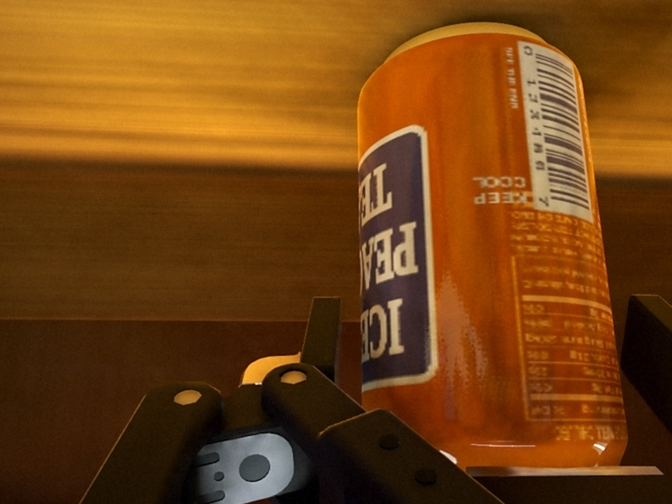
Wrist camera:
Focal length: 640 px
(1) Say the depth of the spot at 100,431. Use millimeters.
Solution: 480 mm
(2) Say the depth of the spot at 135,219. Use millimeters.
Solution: 282 mm
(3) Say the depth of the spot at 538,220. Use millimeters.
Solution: 130 mm
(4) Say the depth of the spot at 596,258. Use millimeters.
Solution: 136 mm
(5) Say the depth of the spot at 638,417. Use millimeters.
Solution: 512 mm
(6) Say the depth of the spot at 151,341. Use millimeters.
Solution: 502 mm
